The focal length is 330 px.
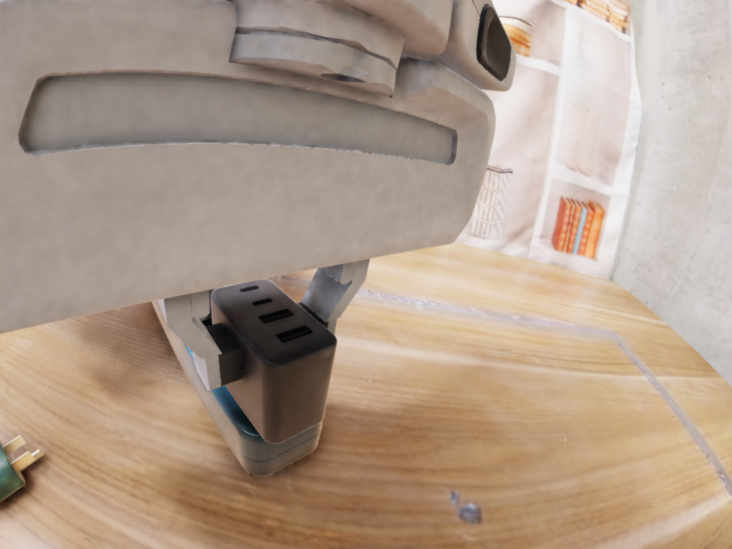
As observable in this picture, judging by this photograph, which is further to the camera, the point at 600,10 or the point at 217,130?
the point at 600,10

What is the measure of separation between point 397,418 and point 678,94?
0.805m

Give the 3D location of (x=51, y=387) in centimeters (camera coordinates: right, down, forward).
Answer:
(-19.6, 7.0, 13.0)

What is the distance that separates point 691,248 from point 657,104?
13.57 inches

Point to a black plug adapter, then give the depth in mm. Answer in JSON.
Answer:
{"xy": [264, 313], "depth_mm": 118}

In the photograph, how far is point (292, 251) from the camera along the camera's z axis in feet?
0.306

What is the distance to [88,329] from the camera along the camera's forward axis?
0.615ft

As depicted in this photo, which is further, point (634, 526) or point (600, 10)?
point (600, 10)

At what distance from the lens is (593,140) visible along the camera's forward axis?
20.01 inches

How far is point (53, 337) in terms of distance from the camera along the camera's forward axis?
0.542 ft

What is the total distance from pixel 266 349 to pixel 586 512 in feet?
0.649

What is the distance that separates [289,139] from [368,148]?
0.096ft

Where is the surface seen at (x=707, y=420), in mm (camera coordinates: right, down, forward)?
(366, 157, 192)

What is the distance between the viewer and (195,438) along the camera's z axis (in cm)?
14.3

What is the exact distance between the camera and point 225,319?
0.372 feet

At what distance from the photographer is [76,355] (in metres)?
0.161

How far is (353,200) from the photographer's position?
102 mm

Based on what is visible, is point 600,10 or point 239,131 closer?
point 239,131
